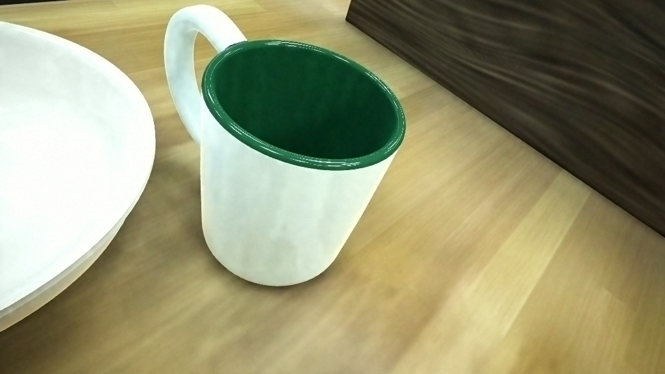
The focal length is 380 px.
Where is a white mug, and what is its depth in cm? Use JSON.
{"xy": [278, 196], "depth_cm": 12.0}
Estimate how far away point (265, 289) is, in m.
0.170
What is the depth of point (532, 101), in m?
0.305
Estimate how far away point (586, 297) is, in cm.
22.1
